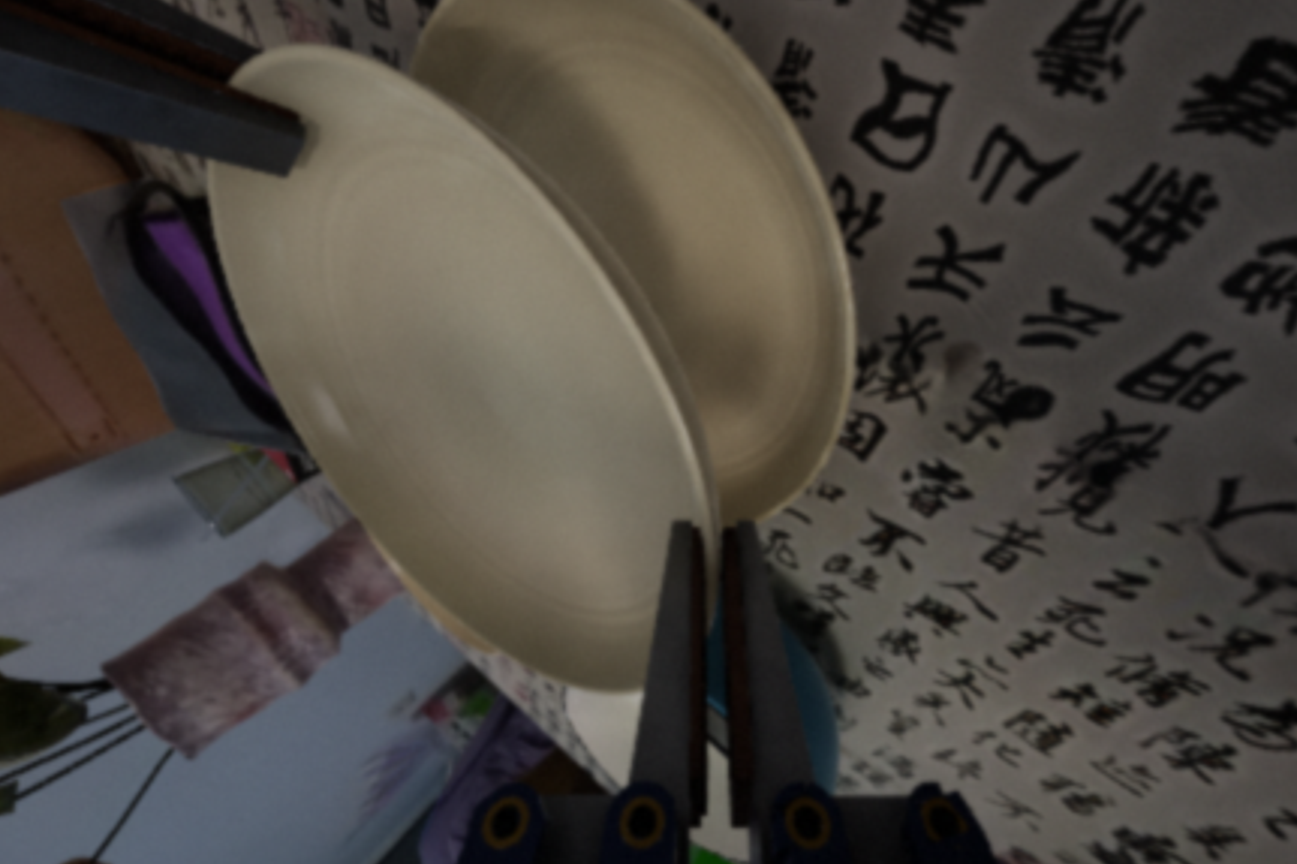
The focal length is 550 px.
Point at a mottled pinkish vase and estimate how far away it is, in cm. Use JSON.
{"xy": [296, 621], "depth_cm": 56.1}
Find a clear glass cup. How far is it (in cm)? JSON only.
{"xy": [248, 489], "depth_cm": 61.4}
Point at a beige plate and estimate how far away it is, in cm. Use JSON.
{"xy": [431, 227], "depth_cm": 15.0}
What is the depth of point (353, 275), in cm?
18.3
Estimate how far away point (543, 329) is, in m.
0.146
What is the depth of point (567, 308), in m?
0.137
